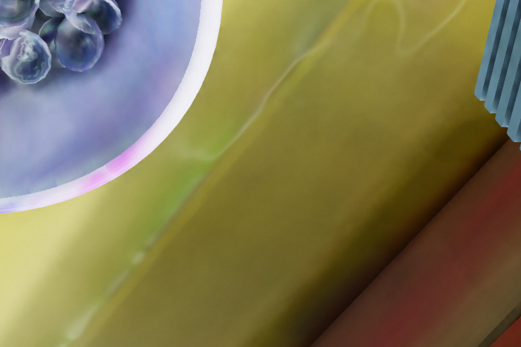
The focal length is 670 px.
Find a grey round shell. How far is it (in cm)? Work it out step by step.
Location: (27, 62)
Edge pixels: (16, 38), (35, 83)
Apparent size = sqrt((35 - 16)**2 + (83 - 38)**2) = 49 px
True size ~ 1.4 cm
Distance = focal length * true size / apparent size = 670 * 1.4 / 49 = 19.1 cm
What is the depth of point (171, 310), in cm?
24.6
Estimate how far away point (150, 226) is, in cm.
23.3
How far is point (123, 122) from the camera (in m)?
0.18
